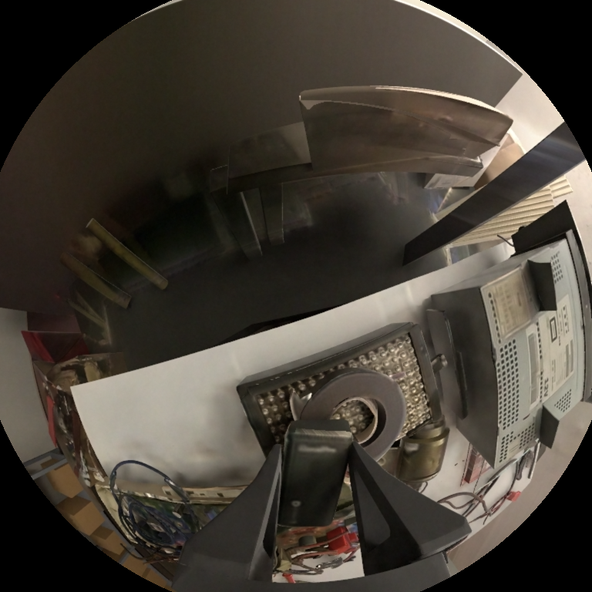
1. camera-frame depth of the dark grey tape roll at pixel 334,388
Approx. 12.7 centimeters.
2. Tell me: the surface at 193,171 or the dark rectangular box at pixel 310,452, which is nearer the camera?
The dark rectangular box at pixel 310,452.
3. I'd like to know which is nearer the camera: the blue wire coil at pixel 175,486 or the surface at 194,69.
The blue wire coil at pixel 175,486.
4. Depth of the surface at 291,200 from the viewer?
Approx. 63.8 centimeters.
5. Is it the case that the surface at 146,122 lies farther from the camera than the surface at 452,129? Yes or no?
Yes.
